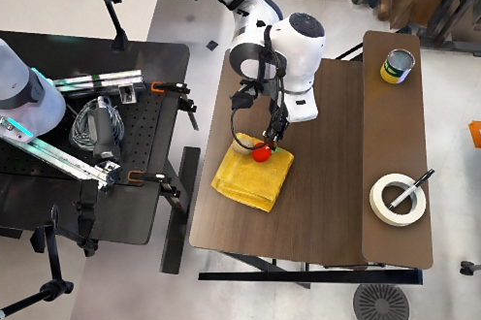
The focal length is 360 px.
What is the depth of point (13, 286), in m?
1.559
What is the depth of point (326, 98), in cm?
106.4
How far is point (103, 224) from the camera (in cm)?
86.7
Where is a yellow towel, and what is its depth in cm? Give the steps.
Location: (239, 172)
Edge pixels: (223, 159), (281, 184)
Size in the image = sqrt((281 - 223)**2 + (184 - 159)**2) = 63 px
True size ~ 17.1 cm
Distance from the camera = focal length * true size / size in the image = 360 * 17.1 / 63 = 97.7 cm
